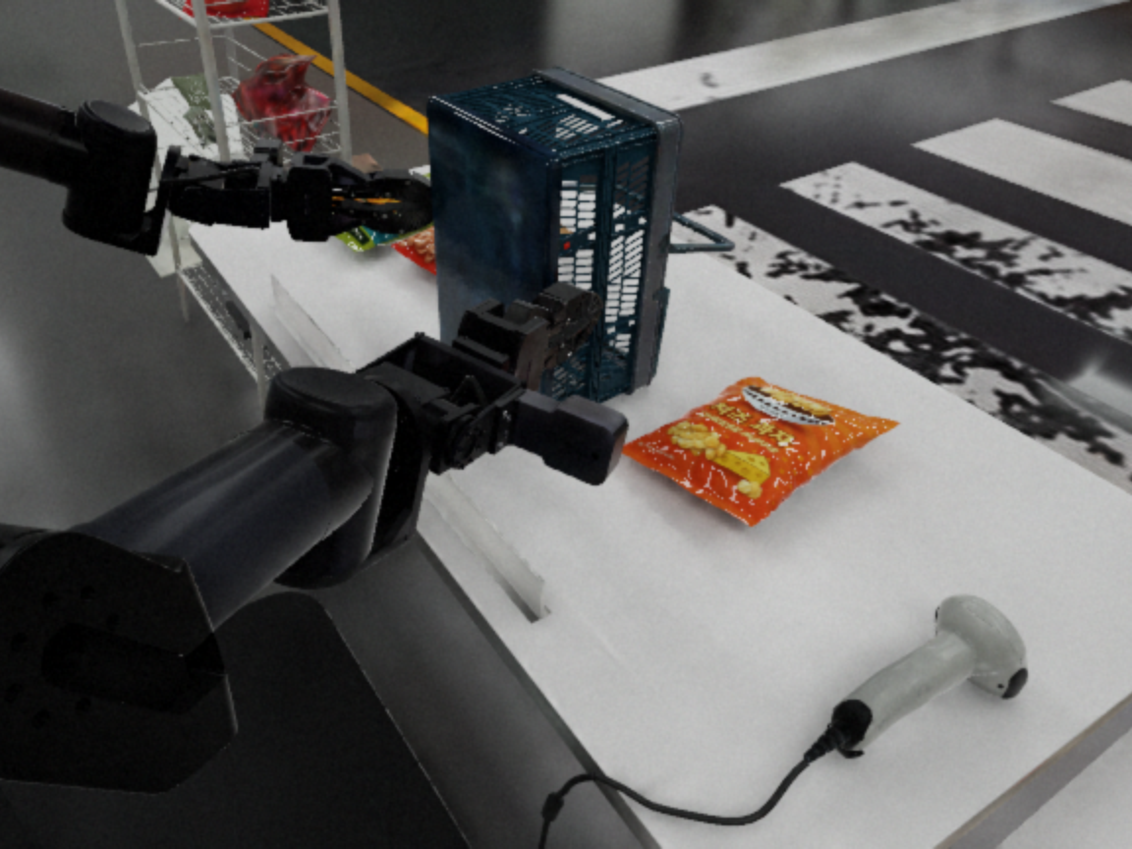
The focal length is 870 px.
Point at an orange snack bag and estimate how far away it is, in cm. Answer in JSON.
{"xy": [767, 427], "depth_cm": 83.1}
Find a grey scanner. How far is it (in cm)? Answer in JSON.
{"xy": [999, 657], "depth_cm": 60.3}
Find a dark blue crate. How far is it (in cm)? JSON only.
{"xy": [484, 187], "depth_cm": 81.8}
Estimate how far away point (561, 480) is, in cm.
85.5
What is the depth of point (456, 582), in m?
0.757
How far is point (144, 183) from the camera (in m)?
0.892
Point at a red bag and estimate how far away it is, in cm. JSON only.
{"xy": [252, 101], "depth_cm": 188.4}
